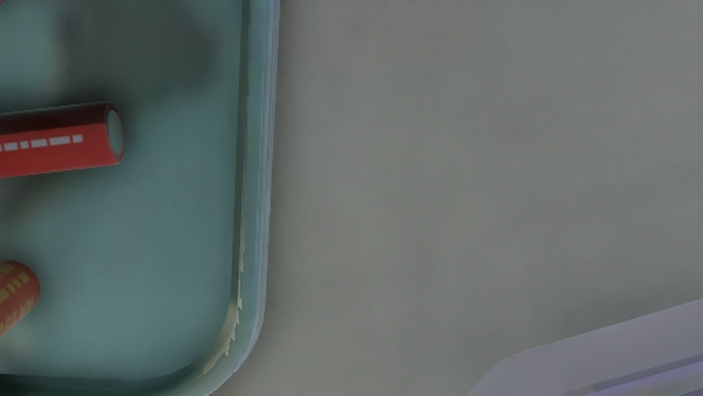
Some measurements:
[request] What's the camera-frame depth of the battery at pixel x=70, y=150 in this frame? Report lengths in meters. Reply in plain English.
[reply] Roughly 0.162 meters.
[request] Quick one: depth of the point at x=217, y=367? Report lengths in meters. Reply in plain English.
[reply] I'd say 0.180 meters.
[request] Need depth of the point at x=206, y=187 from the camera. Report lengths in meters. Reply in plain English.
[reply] It's roughly 0.177 meters from the lens.
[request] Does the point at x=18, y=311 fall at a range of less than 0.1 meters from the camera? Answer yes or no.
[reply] No.
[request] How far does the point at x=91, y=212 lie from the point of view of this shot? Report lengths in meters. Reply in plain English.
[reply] It's roughly 0.178 meters from the lens.
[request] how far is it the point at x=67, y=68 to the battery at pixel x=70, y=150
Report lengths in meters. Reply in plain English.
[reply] Approximately 0.021 meters.
